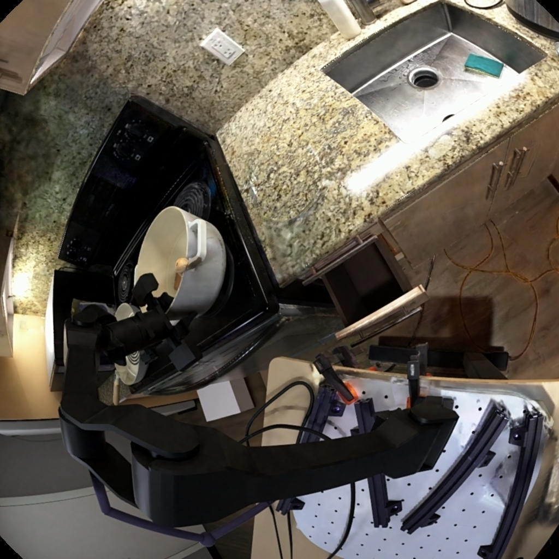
Looking at the cream pan near 125,374 and the white soap bottle near 337,6, the one further back is the cream pan.
Relative to the camera, the sink cabinet door near 415,223 sits at a depth of 62 cm.
The camera is separated from the drawer near 354,289 by 85 cm.
